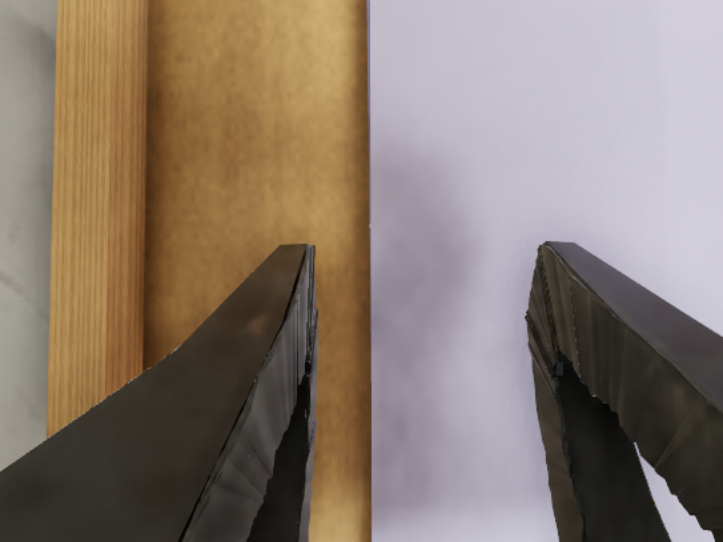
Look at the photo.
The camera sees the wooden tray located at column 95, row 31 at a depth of 96 mm.
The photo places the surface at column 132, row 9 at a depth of 105 mm.
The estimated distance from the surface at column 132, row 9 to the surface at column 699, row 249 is 100 mm.
